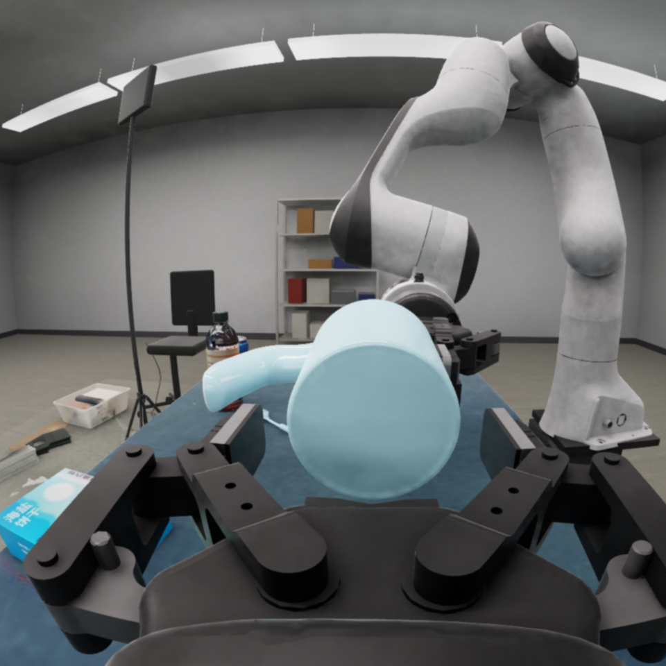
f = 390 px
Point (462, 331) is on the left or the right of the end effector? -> With the gripper as reference, point (462, 331) sits to the right.
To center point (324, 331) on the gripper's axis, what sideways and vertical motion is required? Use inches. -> Aligning the claw with point (324, 331) in the end effector's frame takes 1.0 inches to the left and 1.1 inches up.
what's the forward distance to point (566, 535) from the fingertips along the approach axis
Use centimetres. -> Ignoring sideways offset, point (566, 535) is ahead of the fingertips along the tool axis by 17.7 centimetres.
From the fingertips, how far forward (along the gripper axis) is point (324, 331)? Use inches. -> Moving straight along its axis, the tool tip reaches the level of point (324, 331) after 2.1 inches.
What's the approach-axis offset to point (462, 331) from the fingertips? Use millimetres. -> Point (462, 331) lies ahead of the gripper tips, along the gripper axis, by 165 millimetres.
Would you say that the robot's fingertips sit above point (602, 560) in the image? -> Yes.
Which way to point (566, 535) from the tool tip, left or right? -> To grasp point (566, 535), the jaws have to slide right.
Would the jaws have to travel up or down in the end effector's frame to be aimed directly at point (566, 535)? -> For pointing at point (566, 535), the required vertical shift in the end effector's frame is down.
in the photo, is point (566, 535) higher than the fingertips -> No.
